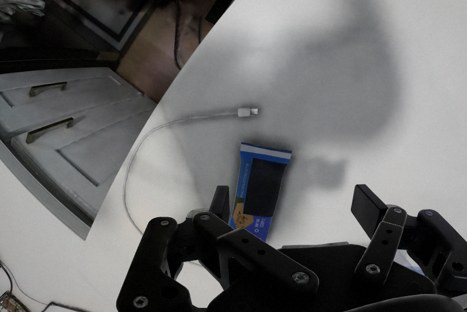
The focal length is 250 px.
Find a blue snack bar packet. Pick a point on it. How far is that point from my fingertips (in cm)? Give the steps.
Where the fingertips would meet: pixel (290, 190), depth ≈ 17.0 cm
Blue snack bar packet: pixel (264, 161), depth ≈ 23.9 cm
Forward = object depth - fingertip depth = 23.9 - 17.0 = 6.9 cm
Right of the fingertips ≈ -1.3 cm
Down from the fingertips ≈ -1.8 cm
Straight-line distance = √(forward² + right² + down²) = √(6.9² + (-1.3)² + (-1.8)²) = 7.2 cm
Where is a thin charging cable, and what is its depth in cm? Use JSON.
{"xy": [250, 111], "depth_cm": 23.2}
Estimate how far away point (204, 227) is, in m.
0.103
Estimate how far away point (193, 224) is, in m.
0.110
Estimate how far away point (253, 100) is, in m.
0.233
